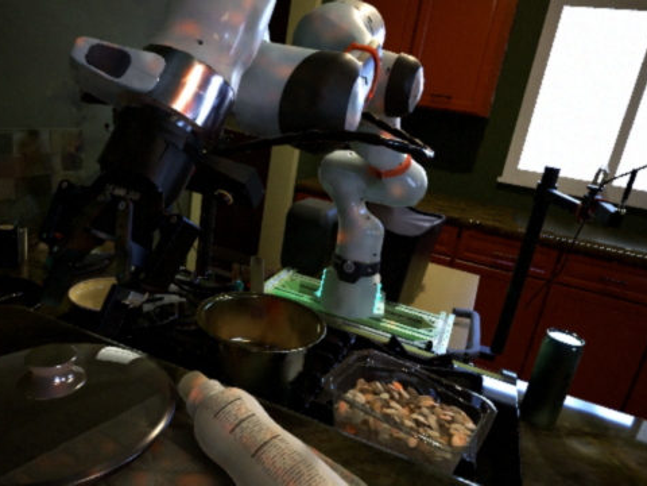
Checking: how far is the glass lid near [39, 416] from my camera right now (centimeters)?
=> 34.1 centimetres
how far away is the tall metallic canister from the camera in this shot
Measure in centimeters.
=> 73.4 centimetres
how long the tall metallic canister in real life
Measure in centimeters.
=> 15.8 centimetres
